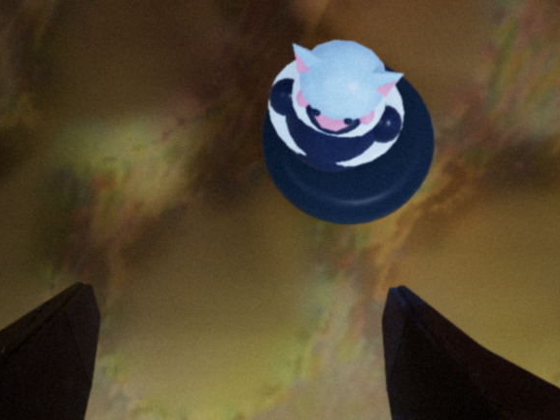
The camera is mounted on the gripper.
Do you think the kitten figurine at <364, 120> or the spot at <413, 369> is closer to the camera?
The spot at <413, 369>.
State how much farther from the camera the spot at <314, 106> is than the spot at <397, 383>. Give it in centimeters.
4.3 cm.
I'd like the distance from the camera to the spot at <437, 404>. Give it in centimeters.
11.1 cm.
